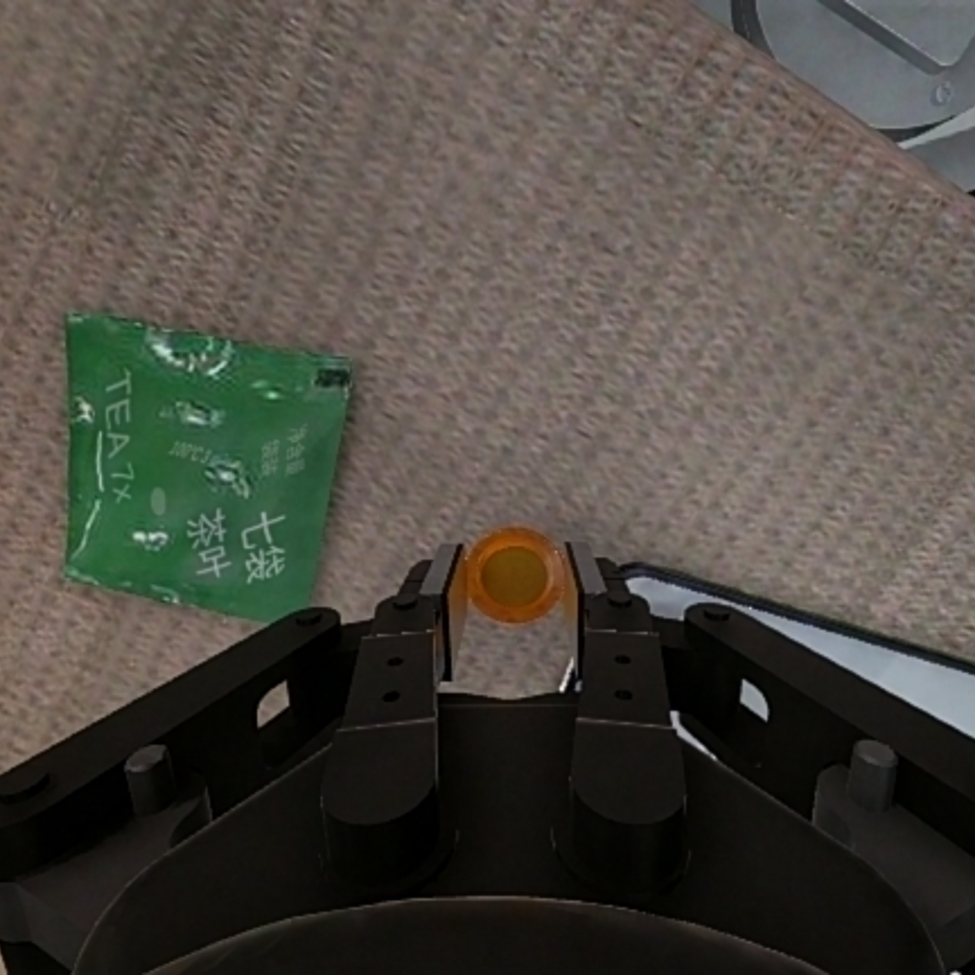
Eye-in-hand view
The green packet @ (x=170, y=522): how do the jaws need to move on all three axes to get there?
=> 11.9cm to the left; 0.6cm up; 3.6cm forward
